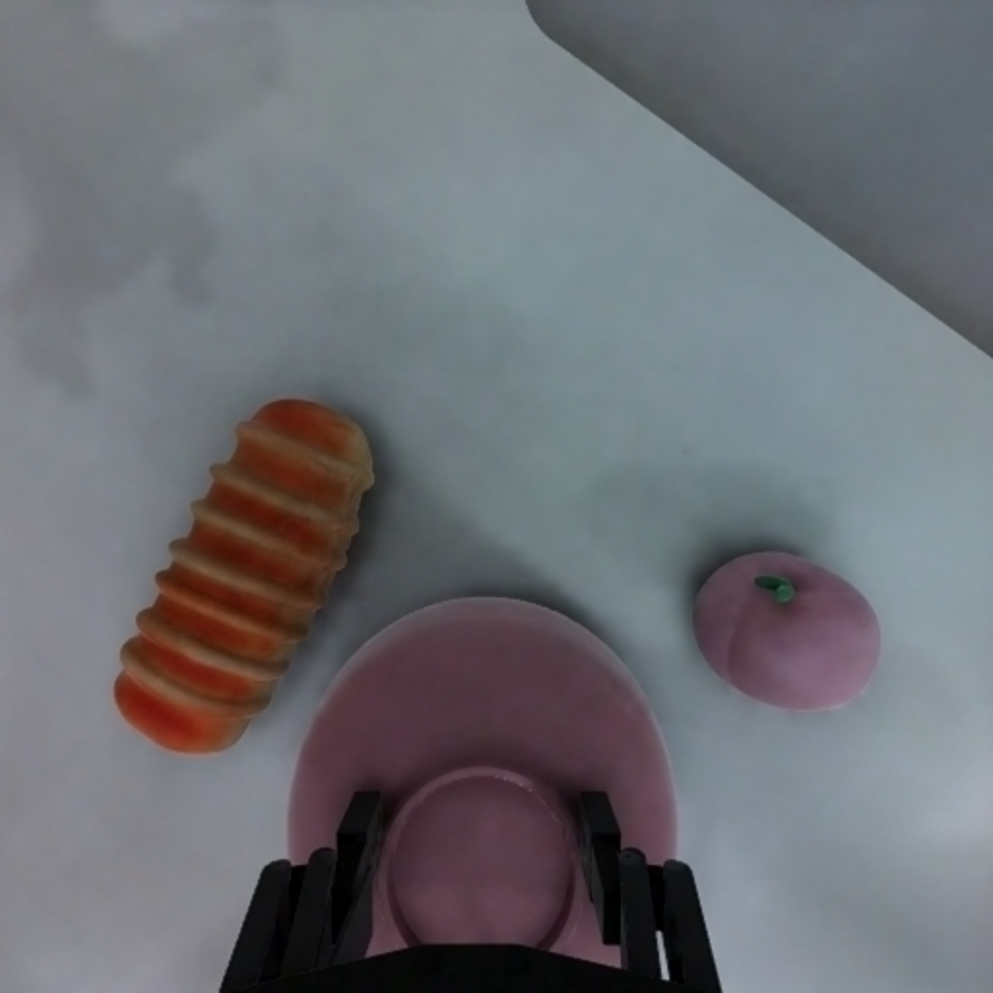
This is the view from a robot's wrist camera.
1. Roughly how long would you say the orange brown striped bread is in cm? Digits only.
14.1
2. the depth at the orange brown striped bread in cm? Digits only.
21.1
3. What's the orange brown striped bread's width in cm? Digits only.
6.1
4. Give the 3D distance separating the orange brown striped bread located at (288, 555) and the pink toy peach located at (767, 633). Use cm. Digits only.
18.3
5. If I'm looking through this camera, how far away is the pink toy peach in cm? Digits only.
20.4
